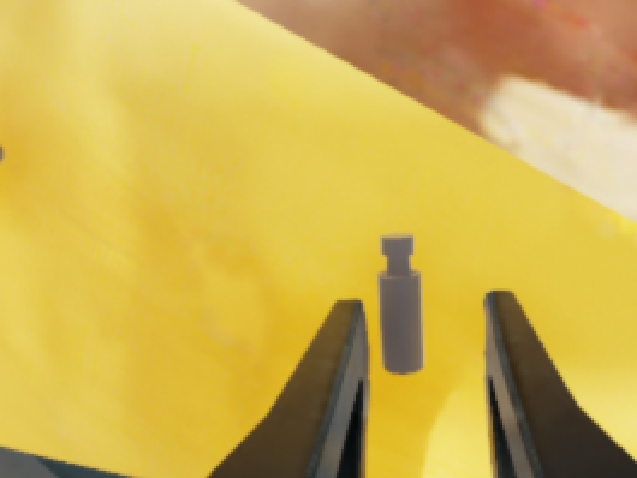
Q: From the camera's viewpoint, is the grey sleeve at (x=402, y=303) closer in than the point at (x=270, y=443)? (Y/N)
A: N
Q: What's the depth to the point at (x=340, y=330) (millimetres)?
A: About 95 mm
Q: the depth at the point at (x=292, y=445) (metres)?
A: About 0.070 m
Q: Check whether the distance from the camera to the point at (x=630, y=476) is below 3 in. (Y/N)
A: Y
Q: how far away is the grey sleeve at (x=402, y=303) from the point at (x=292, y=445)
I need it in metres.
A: About 0.044 m
